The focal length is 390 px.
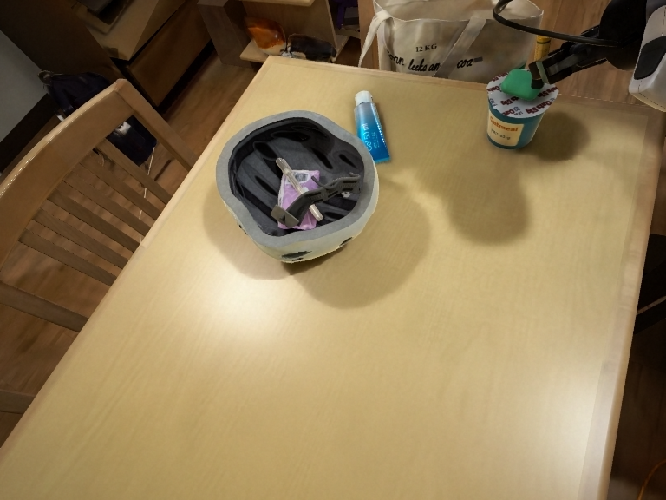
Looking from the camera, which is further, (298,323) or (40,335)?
(40,335)

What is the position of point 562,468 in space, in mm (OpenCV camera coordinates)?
(256, 243, 437)

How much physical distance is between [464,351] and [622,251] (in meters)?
0.255

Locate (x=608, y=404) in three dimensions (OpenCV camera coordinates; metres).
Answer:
(0.320, 0.179, 0.455)

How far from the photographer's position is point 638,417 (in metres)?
1.076

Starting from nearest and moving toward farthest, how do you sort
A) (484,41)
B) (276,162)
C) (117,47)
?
(276,162) → (484,41) → (117,47)

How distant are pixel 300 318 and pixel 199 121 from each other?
5.683 feet

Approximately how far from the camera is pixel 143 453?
0.538m

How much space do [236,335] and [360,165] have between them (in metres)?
0.317

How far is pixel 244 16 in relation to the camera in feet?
6.319

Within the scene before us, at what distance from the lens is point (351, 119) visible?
738 millimetres

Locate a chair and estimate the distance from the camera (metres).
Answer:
(38, 185), 0.727 metres

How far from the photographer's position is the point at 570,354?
48.6 cm

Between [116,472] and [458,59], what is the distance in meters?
0.885

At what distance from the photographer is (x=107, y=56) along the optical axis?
5.621ft

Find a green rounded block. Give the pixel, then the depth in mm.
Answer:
(522,80), 560 mm

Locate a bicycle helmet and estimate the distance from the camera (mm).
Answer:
(256, 212), 619 mm

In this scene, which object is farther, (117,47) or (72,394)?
(117,47)

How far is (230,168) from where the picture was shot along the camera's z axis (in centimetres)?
58.2

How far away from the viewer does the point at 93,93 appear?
167.9cm
